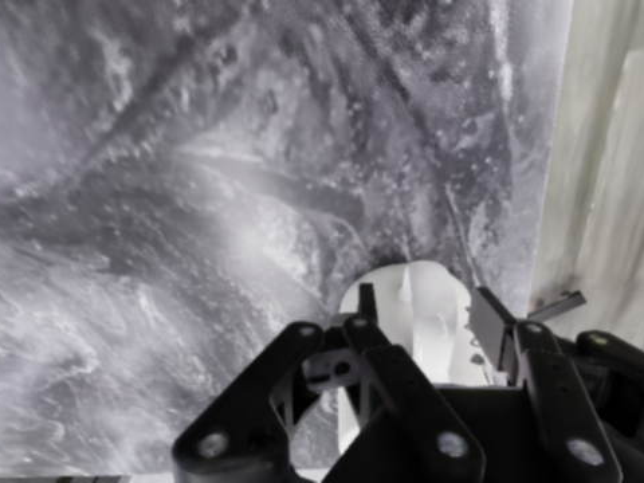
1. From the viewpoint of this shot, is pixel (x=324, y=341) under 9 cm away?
no
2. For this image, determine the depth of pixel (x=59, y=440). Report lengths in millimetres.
Maybe 480 mm.
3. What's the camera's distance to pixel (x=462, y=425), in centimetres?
Close to 6.7 cm.
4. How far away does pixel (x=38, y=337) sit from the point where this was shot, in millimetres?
Maybe 335 mm.
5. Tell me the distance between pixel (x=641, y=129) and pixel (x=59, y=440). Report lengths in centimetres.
It comes to 163.0 cm.
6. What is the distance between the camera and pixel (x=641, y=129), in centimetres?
That's 103.1 cm.
